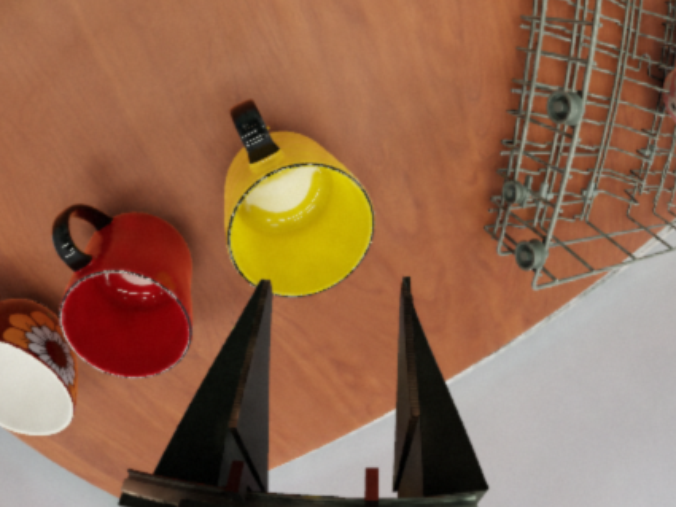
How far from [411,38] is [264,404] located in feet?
0.866

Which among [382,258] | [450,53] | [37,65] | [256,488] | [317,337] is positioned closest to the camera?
[256,488]

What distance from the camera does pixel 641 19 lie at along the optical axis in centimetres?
29.6

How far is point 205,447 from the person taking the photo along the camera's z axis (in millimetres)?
95

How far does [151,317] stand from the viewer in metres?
0.287

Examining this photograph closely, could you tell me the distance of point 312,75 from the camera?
0.259m

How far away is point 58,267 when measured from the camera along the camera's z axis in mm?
268

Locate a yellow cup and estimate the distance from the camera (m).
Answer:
(299, 243), 0.289 m

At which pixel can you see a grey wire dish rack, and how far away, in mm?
(567, 104), 224 mm

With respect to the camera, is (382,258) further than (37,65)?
Yes

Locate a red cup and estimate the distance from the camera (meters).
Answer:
[124, 269], 0.199 meters

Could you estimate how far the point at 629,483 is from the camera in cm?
32.8

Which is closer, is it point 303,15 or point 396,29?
point 303,15

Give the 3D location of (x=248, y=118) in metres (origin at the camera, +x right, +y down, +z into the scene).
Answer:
(-0.047, -0.070, 0.194)

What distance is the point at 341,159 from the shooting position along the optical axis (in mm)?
299

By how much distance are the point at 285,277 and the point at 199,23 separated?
180 millimetres

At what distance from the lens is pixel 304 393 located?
16.81 inches

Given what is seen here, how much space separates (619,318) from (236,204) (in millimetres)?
595

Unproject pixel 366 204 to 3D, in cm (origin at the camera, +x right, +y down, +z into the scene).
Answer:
(1.6, -2.8, 22.4)

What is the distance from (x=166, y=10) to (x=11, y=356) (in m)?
0.318
